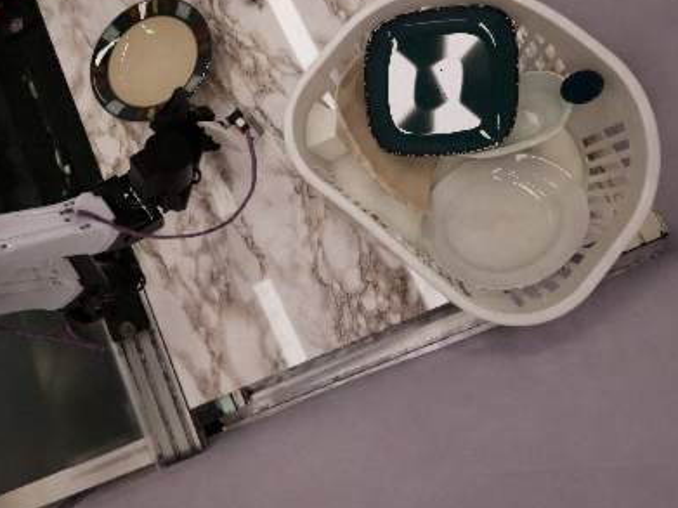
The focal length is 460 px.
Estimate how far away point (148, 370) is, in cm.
77.5
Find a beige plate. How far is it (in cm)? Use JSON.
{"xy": [169, 28], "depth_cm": 76.5}
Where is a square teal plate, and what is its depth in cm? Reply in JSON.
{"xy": [429, 56], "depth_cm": 59.9}
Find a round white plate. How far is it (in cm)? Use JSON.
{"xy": [538, 201], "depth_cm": 61.0}
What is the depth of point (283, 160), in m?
0.742
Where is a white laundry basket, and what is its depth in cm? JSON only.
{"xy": [567, 149], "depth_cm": 64.6}
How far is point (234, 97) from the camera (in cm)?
76.8
